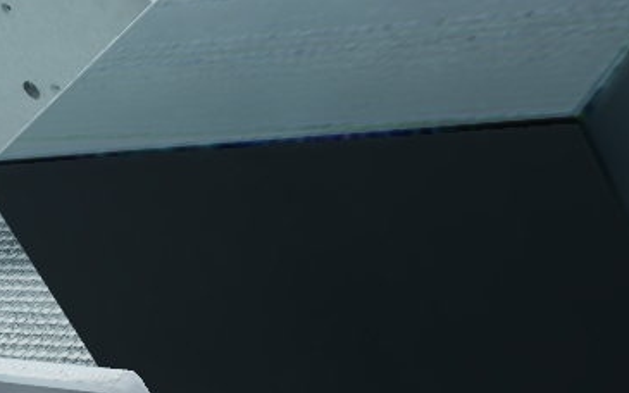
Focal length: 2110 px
Q: Is the point at (467, 102) less than 84 centimetres from the camera?
(a) Yes
(b) No
A: a
Q: Given the point at (93, 314) and the point at (352, 164), return the one closer to the camera.
(a) the point at (93, 314)
(b) the point at (352, 164)
A: b
Q: Give the depth of the point at (572, 154) relative to the camera.
(a) 166.6 centimetres
(b) 98.1 centimetres
(c) 57.8 centimetres
A: c
Q: Distance from the point at (93, 314) to the point at (352, 164)?
(a) 17.5 centimetres
(b) 34.0 centimetres
A: a
